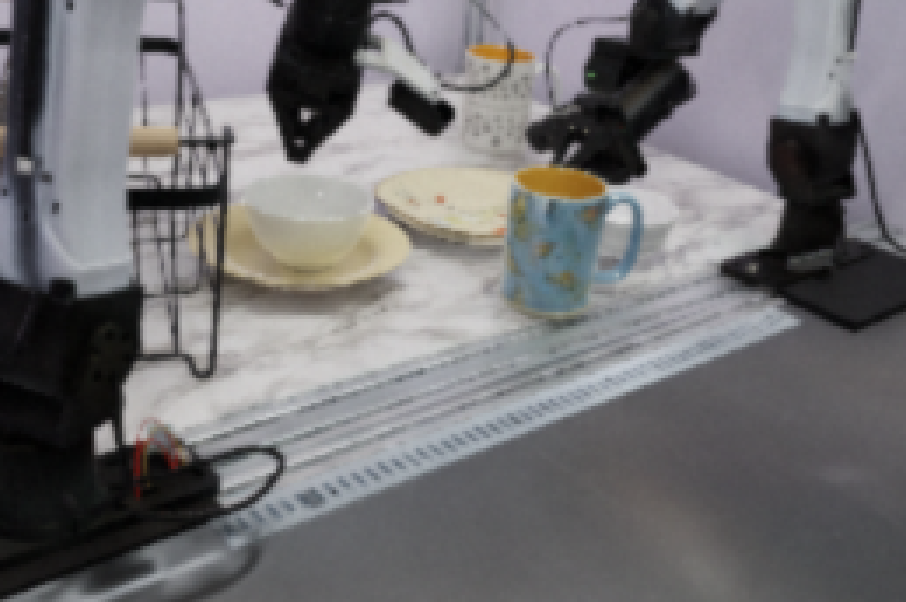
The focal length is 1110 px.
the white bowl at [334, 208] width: 9.9 centimeters.
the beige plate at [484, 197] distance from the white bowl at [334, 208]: 22.2 centimeters.
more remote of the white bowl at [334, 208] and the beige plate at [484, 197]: The beige plate.
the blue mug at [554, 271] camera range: 96.0 centimeters.
